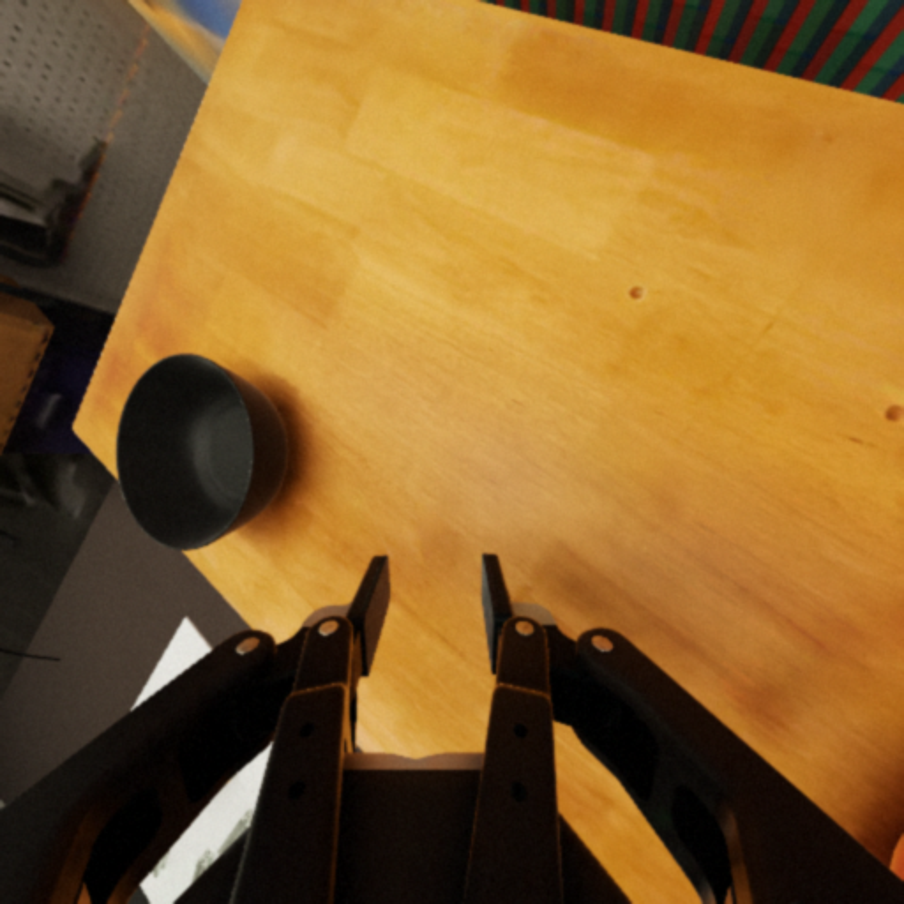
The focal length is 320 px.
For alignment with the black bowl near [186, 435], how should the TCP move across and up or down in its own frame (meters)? Left: 0.275 meters, up: 0.024 meters
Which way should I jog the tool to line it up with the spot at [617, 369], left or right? Right
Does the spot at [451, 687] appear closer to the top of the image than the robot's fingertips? No
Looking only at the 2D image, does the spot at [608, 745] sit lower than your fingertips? Yes
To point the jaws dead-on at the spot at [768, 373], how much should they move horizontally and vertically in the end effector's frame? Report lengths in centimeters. Right: 20.7 centimeters, up: 8.4 centimeters
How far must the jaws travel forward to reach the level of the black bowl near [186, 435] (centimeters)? 21.4 centimeters
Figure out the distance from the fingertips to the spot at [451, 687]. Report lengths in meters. 0.195 meters
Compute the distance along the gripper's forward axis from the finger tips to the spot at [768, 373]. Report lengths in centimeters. 8.8 centimeters
